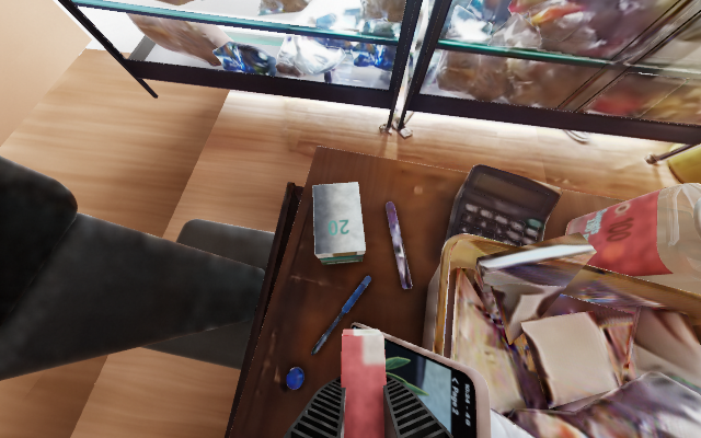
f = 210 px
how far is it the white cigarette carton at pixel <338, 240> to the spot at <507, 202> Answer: ~24.2 cm
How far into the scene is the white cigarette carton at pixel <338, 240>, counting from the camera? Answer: ~23.6 cm
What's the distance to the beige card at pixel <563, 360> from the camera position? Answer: ~17.9 cm
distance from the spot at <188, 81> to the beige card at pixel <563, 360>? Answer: ~175.4 cm
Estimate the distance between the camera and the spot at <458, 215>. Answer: ~29.7 cm
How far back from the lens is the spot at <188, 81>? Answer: ~120.6 cm
